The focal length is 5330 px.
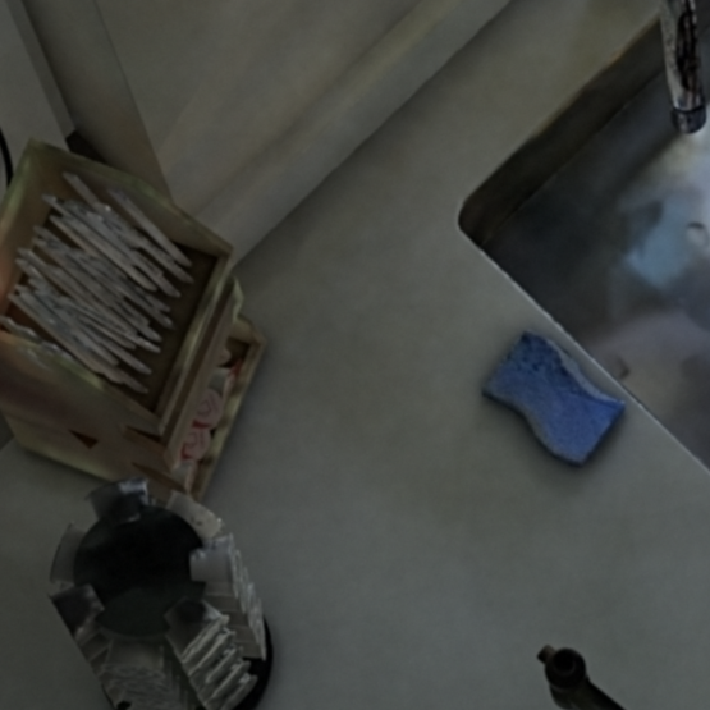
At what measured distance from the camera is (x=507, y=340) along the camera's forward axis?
4.46m

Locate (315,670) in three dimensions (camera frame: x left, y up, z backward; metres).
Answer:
(0.033, -0.261, -4.405)

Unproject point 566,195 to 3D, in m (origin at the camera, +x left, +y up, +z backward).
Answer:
(-0.185, 0.140, -4.665)

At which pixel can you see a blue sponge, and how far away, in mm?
(550, 397), 4426 mm

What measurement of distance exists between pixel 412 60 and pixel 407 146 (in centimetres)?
9.2

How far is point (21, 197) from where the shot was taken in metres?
4.13

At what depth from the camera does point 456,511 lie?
174.44 inches

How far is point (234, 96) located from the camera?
424.7 centimetres

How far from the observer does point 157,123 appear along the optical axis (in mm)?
4150

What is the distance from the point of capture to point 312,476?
4.45m

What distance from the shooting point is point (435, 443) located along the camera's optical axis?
14.590 ft

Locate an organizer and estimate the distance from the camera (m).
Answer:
[73, 323], 4.119 m

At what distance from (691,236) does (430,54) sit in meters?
0.32

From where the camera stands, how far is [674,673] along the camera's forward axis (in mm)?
4382

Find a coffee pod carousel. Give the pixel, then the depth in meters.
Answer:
[140, 613], 4.084 meters
